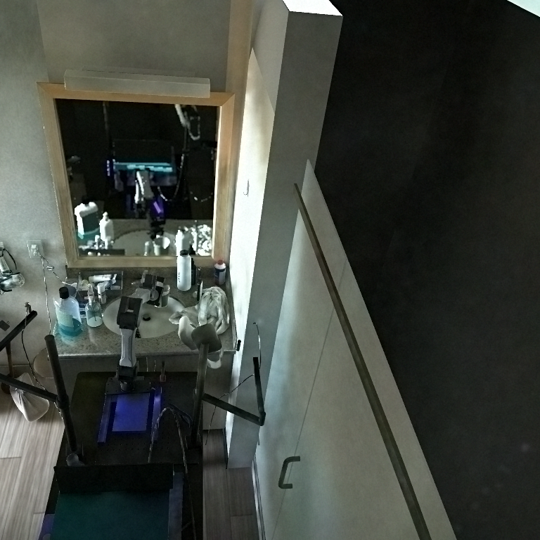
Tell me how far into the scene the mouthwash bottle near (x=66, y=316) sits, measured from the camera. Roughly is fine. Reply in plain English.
Its depth is about 8 feet.

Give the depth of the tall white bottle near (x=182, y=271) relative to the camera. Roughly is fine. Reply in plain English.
The camera is 9 feet from the tall white bottle near (x=182, y=271).

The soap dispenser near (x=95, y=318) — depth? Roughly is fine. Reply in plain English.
About 8 feet.

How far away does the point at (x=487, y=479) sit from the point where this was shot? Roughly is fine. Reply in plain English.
Somewhere near 7 feet.

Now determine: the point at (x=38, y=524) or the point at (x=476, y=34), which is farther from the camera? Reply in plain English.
I think the point at (x=38, y=524).

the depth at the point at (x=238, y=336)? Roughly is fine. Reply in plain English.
Maybe 8 feet.

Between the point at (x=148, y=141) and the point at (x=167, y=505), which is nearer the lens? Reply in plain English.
Going with the point at (x=167, y=505).

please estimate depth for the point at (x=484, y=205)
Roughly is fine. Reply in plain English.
Its depth is about 7 feet.

